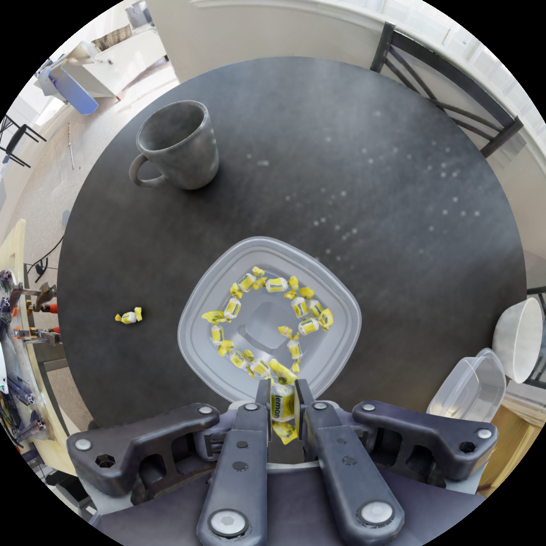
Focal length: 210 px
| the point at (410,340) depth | 253 mm |
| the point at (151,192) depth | 286 mm |
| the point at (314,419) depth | 62 mm |
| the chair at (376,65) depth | 340 mm |
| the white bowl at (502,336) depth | 206 mm |
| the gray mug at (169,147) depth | 176 mm |
